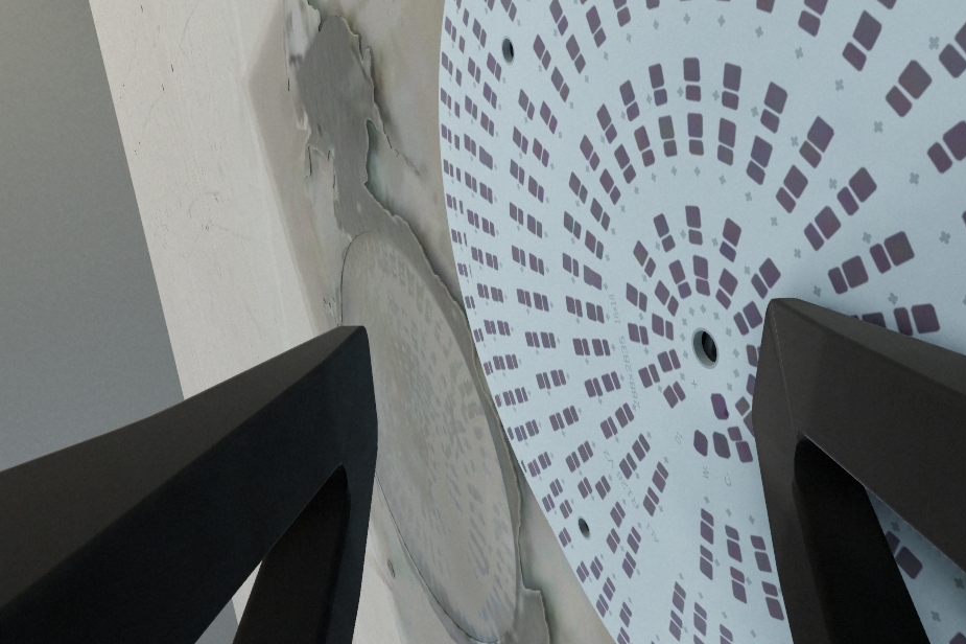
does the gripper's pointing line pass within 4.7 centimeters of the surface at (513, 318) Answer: Yes.
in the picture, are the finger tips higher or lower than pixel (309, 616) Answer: Higher.
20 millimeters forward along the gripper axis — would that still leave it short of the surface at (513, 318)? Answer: Yes.
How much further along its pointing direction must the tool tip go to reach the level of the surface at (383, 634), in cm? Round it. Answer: 20 centimeters.
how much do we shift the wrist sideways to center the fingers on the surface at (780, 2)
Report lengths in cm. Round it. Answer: Right 2 centimeters.
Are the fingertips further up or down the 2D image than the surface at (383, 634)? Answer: Up.
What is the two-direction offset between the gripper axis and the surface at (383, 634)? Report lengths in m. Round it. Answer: Left 0.07 meters, down 0.28 meters.
